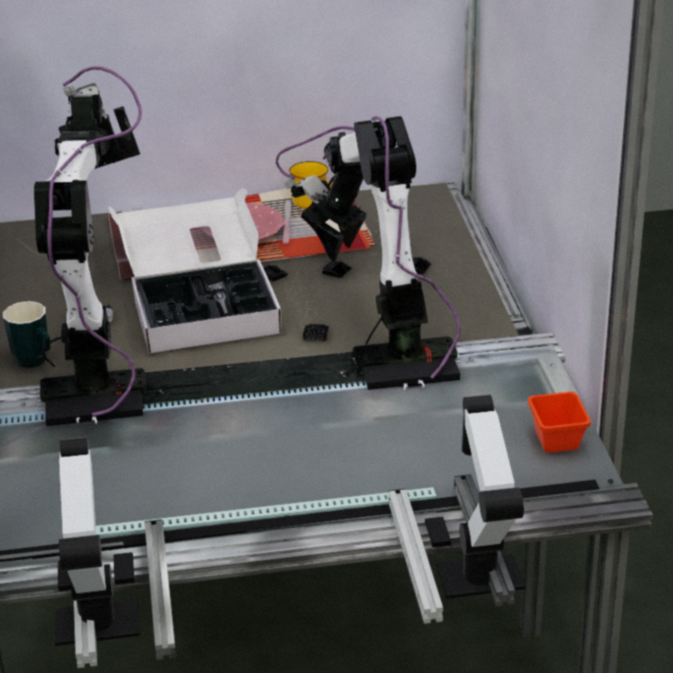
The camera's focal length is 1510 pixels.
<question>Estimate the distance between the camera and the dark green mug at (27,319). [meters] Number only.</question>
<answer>3.01</answer>
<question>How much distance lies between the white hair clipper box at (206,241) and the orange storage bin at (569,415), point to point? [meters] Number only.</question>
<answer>0.94</answer>
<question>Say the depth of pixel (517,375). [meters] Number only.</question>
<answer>2.93</answer>
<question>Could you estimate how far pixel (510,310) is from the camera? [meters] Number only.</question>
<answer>3.17</answer>
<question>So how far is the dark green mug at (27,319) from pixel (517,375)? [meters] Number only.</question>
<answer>0.97</answer>
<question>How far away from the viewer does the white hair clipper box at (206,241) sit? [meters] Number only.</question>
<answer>3.28</answer>
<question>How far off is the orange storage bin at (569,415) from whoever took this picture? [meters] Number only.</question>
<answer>2.77</answer>
